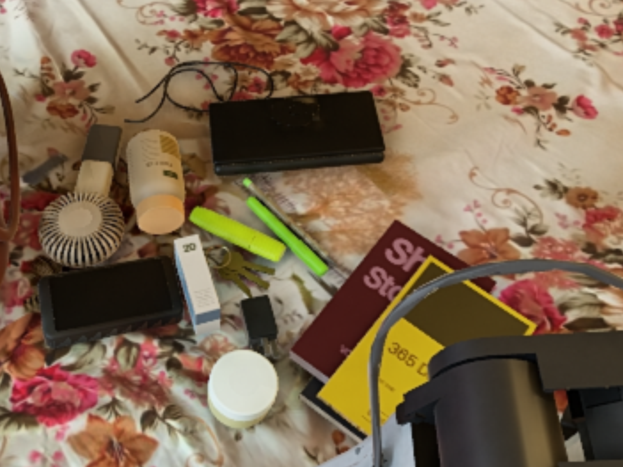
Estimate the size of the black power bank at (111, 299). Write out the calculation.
Real span ≈ 13.1 cm
Endpoints: (40, 313), (179, 287)
Apparent span = √((179 - 40)² + (313 - 287)²) = 141 px
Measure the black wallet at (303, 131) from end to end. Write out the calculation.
Real span ≈ 19.1 cm
Endpoints: (211, 139), (381, 126)
Apparent span = √((381 - 211)² + (139 - 126)²) = 170 px
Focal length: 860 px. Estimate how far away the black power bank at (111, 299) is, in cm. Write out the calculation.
Depth = focal length · real span / apparent span = 860 · 13.1 / 141 = 79.9 cm
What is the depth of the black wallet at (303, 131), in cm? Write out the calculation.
Depth = focal length · real span / apparent span = 860 · 19.1 / 170 = 96.6 cm
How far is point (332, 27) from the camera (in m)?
1.108
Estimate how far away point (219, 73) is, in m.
1.059
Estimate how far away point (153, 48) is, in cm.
108.6
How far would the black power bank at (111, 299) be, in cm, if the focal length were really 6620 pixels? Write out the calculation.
Depth = focal length · real span / apparent span = 6620 · 13.1 / 141 = 615.0 cm
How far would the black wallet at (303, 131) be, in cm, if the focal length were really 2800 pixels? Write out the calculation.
Depth = focal length · real span / apparent span = 2800 · 19.1 / 170 = 314.6 cm
